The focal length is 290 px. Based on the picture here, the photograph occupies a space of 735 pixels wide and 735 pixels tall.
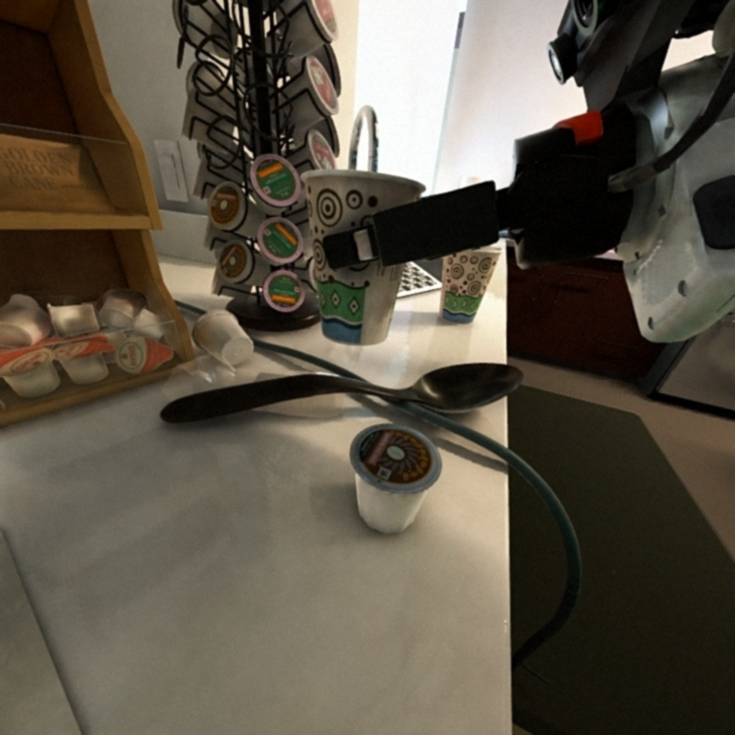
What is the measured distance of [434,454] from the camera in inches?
6.40

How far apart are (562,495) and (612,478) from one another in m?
0.318

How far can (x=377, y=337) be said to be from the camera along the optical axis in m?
0.236

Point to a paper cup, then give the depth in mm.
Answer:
(475, 273), 427 mm

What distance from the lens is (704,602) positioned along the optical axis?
3.047ft

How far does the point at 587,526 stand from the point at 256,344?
4.596 feet

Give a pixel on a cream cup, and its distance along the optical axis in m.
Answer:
[85, 321], 0.261 m

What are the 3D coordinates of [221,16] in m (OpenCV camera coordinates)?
(-0.148, -0.355, 0.297)

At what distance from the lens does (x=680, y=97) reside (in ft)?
0.398

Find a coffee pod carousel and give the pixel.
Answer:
(259,79)

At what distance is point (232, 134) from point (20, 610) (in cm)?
40.8

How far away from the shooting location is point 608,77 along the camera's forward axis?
0.145 meters

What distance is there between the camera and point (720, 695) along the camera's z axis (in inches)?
29.35

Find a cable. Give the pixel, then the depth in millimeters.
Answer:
(574, 590), 218 millimeters

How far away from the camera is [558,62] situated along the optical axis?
0.166 m

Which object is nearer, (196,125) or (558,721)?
(196,125)

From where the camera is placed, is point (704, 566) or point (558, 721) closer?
point (558, 721)

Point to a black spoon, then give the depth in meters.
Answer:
(456, 397), 0.285 meters

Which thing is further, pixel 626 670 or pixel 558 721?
pixel 626 670

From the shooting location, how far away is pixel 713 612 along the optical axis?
905mm

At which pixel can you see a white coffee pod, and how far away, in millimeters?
(385, 501), 148 millimeters

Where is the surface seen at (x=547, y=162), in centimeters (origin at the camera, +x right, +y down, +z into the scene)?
(9.0, -10.3, 14.6)

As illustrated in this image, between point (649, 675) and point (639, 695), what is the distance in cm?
6.8
